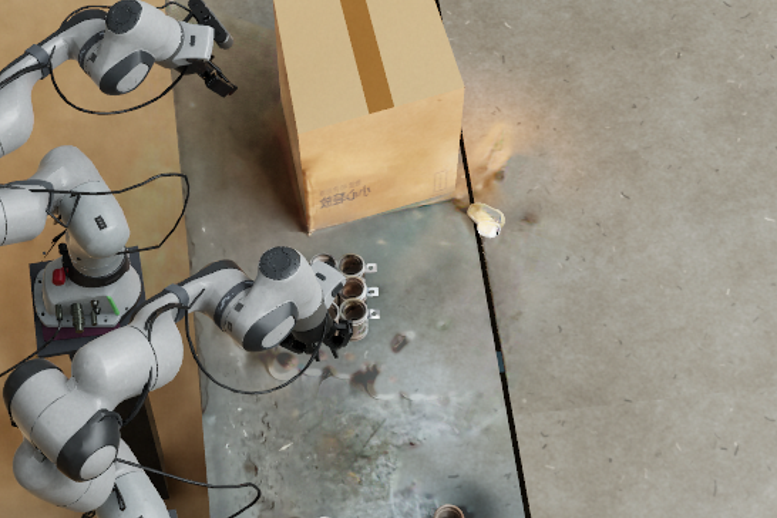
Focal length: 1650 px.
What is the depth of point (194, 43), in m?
3.018
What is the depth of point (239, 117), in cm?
369.3
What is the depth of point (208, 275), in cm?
278.5
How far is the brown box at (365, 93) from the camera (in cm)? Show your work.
Actual size: about 38.3 cm
Edges: (284, 114), (459, 71)
Size in the image = sqrt((459 - 284)^2 + (114 - 71)^2) = 180 px
Depth = focal length * actual size / size in the image = 1650 * 38.3 / 180 = 351.1 cm
